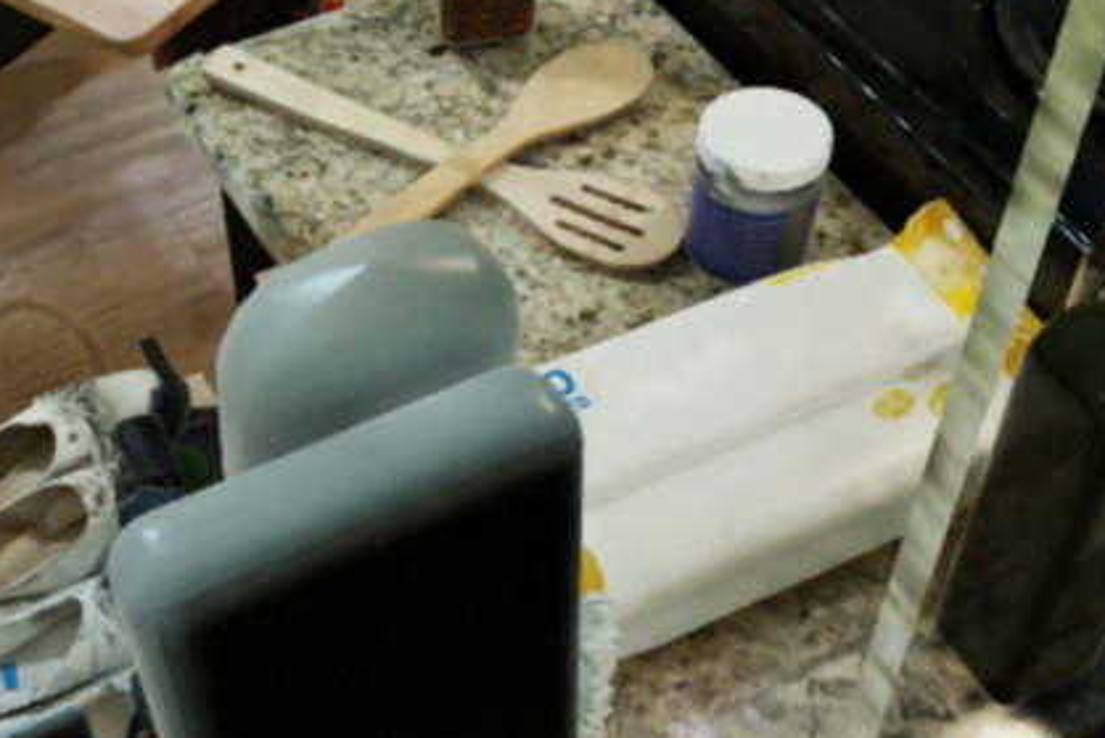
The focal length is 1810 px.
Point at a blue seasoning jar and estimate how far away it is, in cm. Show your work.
Position in the image: (775, 244)
Edges: (687, 212), (811, 233)
Size in pixels = sqrt((811 - 687)^2 + (233 - 212)^2) = 126 px
Physical size: about 6.3 cm
Distance = focal length * physical size / size in pixels = 1810 * 6.3 / 126 = 90.5 cm
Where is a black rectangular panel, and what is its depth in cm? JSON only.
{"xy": [358, 636], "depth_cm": 38.2}
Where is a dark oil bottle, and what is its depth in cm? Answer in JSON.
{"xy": [1016, 559], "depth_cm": 71.9}
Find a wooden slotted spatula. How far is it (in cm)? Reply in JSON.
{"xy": [532, 189], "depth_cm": 97.2}
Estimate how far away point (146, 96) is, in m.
2.33
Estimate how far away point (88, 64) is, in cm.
237.4
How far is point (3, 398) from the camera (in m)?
2.01
